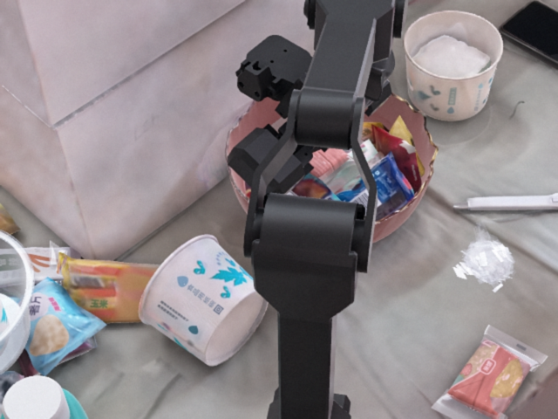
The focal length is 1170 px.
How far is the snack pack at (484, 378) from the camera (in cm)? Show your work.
True size ≈ 5.6 cm
Endpoints: (464, 365), (513, 397)
Size in the image = √((513 - 464)² + (397 - 365)²) = 59 px
Depth = focal length × true size / size in the image = 1170 × 5.6 / 59 = 111.1 cm
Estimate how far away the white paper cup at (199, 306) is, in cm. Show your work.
True size ≈ 9.7 cm
Endpoints: (169, 337), (240, 266)
Size in the image = √((240 - 169)² + (337 - 266)²) = 100 px
Depth = focal length × true size / size in the image = 1170 × 9.7 / 100 = 113.5 cm
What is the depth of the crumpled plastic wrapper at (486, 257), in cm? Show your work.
True size ≈ 5.6 cm
Endpoints: (468, 247), (516, 273)
Size in the image = √((516 - 468)² + (273 - 247)²) = 55 px
Depth = focal length × true size / size in the image = 1170 × 5.6 / 55 = 119.1 cm
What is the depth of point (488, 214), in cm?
127.0
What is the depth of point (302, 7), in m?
1.26
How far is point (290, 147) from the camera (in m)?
0.80
